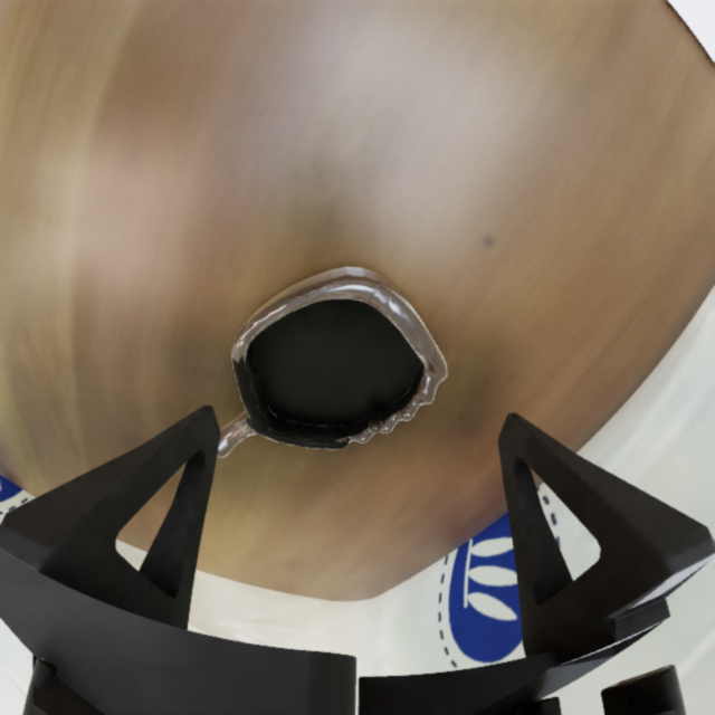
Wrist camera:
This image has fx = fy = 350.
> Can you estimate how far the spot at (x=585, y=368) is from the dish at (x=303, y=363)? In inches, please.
5.2 inches.
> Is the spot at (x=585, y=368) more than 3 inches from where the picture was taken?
Yep.
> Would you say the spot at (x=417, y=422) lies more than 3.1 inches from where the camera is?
Yep.
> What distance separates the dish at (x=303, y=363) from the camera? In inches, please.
5.0 inches.
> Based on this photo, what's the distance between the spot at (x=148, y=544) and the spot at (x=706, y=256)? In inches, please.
18.0 inches.
